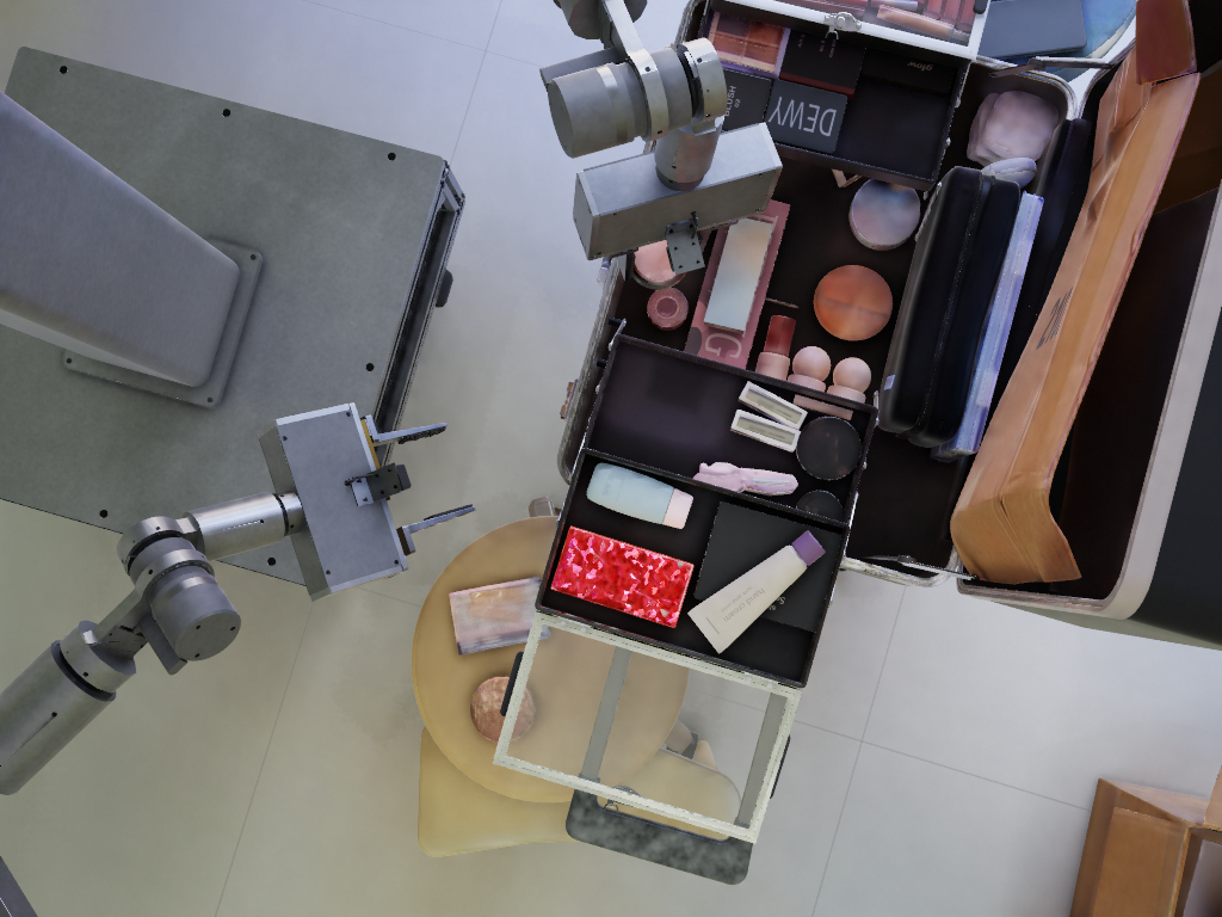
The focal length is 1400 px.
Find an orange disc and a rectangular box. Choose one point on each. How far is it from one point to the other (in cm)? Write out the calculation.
Orange disc: pixel (851, 307), depth ≈ 144.9 cm
Rectangular box: pixel (746, 257), depth ≈ 143.4 cm
Gap in the image plane ≈ 12.1 cm
Depth gap = 144.9 − 143.4 = 1.5 cm
Straight-line distance = √(gap in the image plane² + depth gap²) = √(12.1² + 1.5²) = 12.2 cm
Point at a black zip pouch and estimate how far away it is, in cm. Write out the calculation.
Location: (933, 387)
Edge pixels: (910, 441), (982, 171)
Size in the image = √((982 − 910)² + (441 − 171)²) = 279 px
Actual size ≈ 26.8 cm
Depth = focal length × actual size / size in the image = 1400 × 26.8 / 279 = 134.5 cm
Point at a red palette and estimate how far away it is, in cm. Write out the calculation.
Location: (605, 578)
Edge pixels: (559, 557), (684, 596)
Size in the image = √((684 − 559)² + (596 − 557)²) = 131 px
Actual size ≈ 12.2 cm
Depth = focal length × actual size / size in the image = 1400 × 12.2 / 131 = 130.4 cm
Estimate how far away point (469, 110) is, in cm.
205.0
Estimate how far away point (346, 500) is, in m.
1.280
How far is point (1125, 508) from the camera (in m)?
1.113
